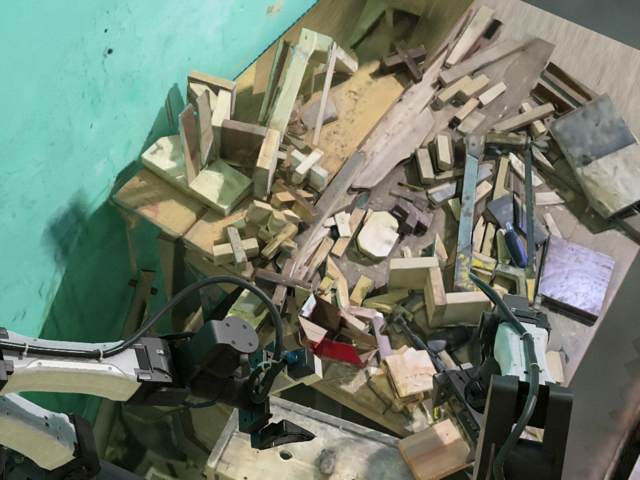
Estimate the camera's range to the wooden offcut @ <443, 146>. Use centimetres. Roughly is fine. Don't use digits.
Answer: Two hundred seven centimetres.
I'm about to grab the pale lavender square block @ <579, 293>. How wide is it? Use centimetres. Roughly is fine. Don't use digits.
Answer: Twelve centimetres.
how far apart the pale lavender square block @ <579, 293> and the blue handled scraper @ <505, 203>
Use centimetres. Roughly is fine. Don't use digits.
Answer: Twenty-two centimetres.
